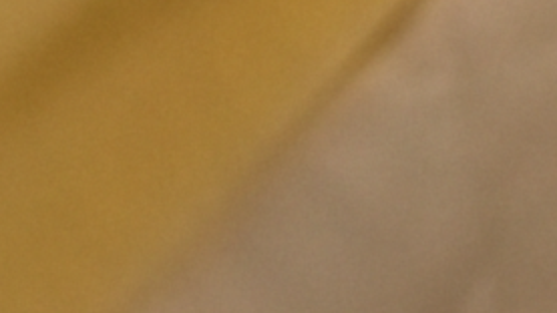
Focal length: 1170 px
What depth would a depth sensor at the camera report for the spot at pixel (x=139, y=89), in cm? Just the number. 8.4
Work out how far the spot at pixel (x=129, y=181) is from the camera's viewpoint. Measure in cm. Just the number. 8.5
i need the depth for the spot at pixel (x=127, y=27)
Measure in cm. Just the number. 8.2
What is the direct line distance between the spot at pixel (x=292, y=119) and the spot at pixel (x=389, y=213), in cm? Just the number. 1.1
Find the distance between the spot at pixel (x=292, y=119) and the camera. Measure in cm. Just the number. 8.6
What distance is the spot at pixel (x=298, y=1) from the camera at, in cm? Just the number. 8.4
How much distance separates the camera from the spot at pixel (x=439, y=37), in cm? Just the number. 8.7
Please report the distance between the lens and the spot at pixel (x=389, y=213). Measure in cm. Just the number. 8.9
